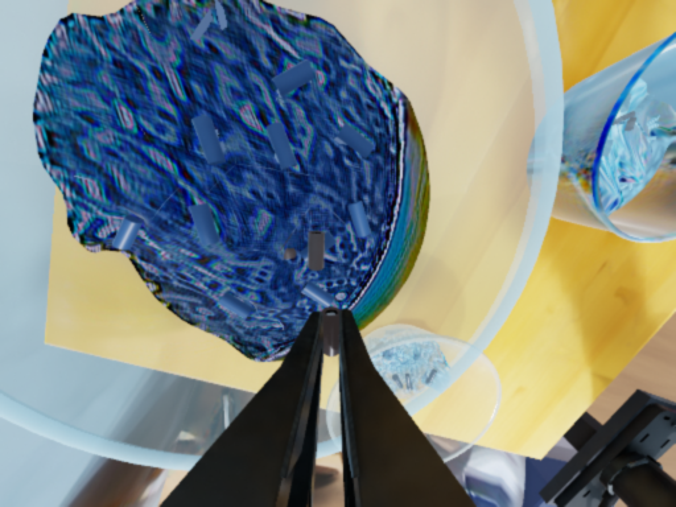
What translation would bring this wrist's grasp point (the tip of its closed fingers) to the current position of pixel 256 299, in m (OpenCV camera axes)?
(-0.048, -0.001, 0.038)

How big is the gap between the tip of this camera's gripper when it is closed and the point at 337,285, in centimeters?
4.4

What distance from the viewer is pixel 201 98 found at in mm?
108

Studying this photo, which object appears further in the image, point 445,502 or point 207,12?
point 207,12

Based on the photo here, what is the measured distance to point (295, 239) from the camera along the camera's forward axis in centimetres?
11.7

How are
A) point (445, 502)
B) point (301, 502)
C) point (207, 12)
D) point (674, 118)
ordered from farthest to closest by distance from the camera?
point (674, 118)
point (207, 12)
point (301, 502)
point (445, 502)

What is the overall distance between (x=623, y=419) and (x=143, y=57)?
0.581 meters

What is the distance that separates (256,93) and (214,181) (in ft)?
0.165

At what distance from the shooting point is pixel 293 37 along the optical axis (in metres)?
0.114

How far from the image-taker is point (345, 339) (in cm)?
7.2

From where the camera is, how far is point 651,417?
0.262 m

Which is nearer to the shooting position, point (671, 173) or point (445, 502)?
point (445, 502)

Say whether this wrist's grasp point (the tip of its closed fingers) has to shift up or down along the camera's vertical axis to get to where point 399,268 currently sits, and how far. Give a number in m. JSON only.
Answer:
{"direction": "up", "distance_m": 0.019}

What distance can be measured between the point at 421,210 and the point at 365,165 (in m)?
0.047

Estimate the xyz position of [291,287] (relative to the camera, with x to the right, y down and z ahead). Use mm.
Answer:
(-28, 20, 129)

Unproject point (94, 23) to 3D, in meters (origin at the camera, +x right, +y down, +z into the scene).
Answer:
(-0.114, -0.107, 0.101)

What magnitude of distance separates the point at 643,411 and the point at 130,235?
1.847 ft

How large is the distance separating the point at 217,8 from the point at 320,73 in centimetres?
5.7

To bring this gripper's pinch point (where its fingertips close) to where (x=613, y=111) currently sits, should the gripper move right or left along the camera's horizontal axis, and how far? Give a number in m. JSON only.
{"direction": "right", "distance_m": 0.152}

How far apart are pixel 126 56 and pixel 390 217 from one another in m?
0.157

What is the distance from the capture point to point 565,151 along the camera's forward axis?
0.469 feet

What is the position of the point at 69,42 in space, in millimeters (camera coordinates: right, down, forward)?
(-123, -96, 99)

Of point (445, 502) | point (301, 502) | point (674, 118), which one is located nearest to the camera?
point (445, 502)

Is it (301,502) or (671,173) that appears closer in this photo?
(301,502)

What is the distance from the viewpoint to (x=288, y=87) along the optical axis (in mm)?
112

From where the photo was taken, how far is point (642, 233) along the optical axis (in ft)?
0.510

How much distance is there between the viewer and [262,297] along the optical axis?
13.3cm
